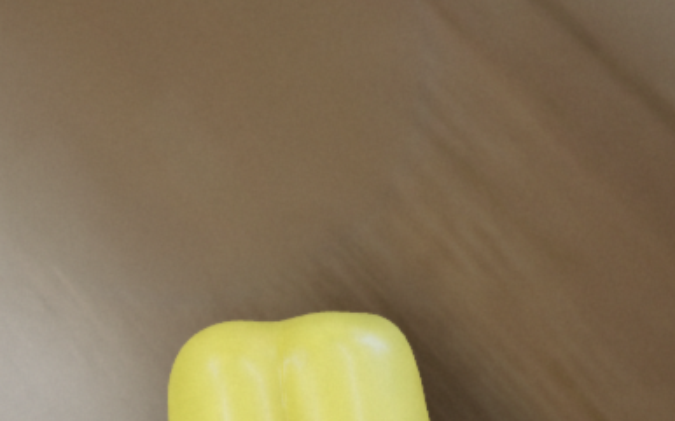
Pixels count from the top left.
The range from the camera to pixel x=424, y=63 is 19.2 centimeters.
Along the camera's viewing axis, pixel x=556, y=84 is 19.2 centimeters out.
Pixel x=480, y=41 lies at a distance from pixel x=424, y=63 of about 1.3 centimeters.
Pixel x=118, y=261 appears at a camera distance of 18.2 centimeters.
Pixel x=111, y=365 sits 17.8 centimeters from the camera.
